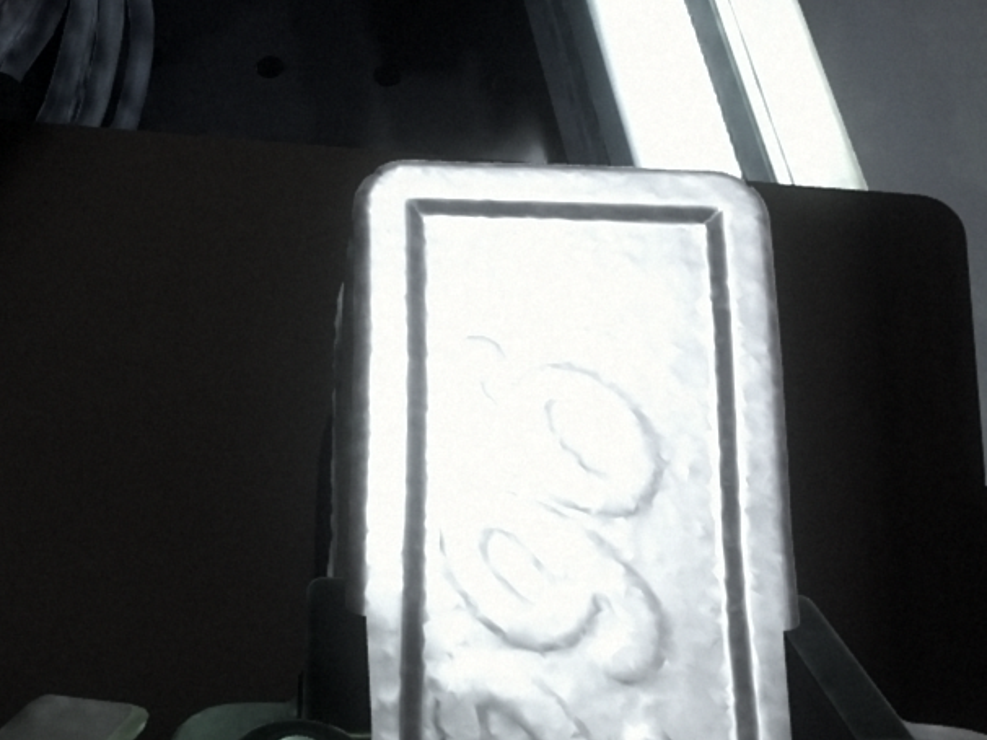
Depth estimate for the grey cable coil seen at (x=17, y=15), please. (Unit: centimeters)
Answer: 29.0 cm.
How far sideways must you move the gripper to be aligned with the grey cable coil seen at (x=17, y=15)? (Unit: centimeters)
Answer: Left 8.9 cm.
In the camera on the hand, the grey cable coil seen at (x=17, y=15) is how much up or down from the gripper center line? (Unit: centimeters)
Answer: Up 6.4 cm.
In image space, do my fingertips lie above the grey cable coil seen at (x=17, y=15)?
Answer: No.
